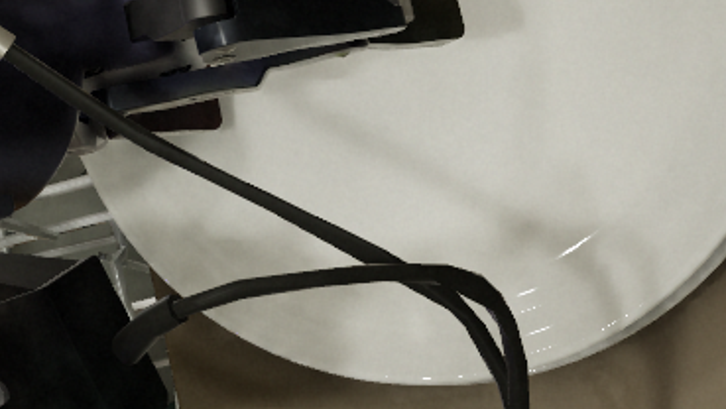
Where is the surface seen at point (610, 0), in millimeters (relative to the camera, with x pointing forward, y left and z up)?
(1138, -66, 54)

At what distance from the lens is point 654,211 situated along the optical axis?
3.696 ft

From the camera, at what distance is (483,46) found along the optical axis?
1.141m

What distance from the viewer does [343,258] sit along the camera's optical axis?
1.139 metres

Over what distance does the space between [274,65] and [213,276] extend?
4.75 inches

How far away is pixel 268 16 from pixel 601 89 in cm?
17.0

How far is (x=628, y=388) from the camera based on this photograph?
1145mm

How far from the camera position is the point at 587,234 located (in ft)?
3.710

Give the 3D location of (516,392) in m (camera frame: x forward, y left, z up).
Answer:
(0.970, -0.035, -0.043)

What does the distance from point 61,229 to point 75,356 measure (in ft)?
1.890

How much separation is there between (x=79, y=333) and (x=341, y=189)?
0.745 feet

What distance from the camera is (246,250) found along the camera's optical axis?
113.9 centimetres

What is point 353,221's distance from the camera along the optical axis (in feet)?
3.743

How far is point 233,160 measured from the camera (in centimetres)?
114.5

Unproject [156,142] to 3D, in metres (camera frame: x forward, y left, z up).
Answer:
(0.964, 0.047, 0.014)

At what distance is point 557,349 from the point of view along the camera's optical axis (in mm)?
1119
